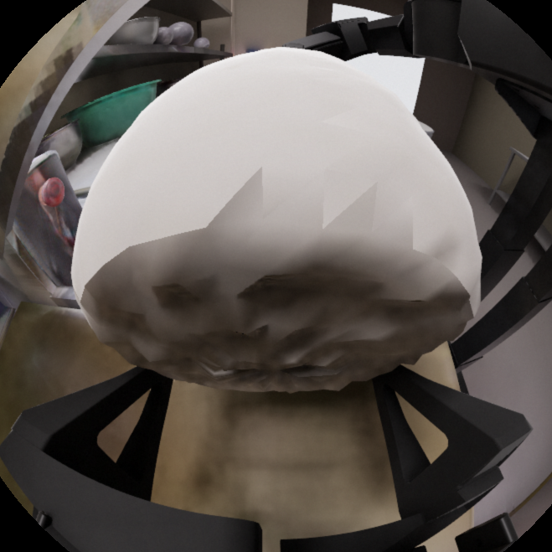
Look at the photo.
Which of the red stop button at pixel (x=55, y=184) and the metal shelf rack at pixel (x=179, y=50) is at the front, depth-wise? -> That's the red stop button.
Which of the large white dough roll at pixel (x=328, y=190) and the surface at (x=69, y=162) is at the front, depth-wise? -> That's the large white dough roll at pixel (x=328, y=190).
Which of the surface at (x=311, y=293) and the surface at (x=335, y=461) is at the front, depth-wise? -> That's the surface at (x=311, y=293).
Which of the surface at (x=120, y=448) and the surface at (x=99, y=121) is at the front, depth-wise? -> That's the surface at (x=120, y=448).
